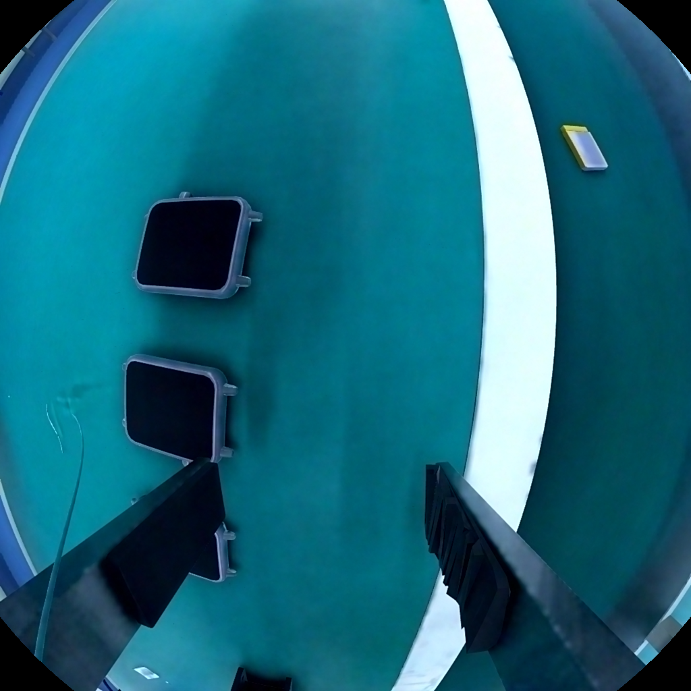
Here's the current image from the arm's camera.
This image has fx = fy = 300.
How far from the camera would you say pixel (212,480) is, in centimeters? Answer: 7.2
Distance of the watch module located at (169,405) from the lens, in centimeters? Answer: 10.2
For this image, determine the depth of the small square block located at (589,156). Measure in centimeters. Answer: 10.3
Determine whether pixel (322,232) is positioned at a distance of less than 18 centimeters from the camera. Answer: yes
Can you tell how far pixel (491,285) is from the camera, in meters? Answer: 0.108
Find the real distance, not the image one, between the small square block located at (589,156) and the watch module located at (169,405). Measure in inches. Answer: 9.3
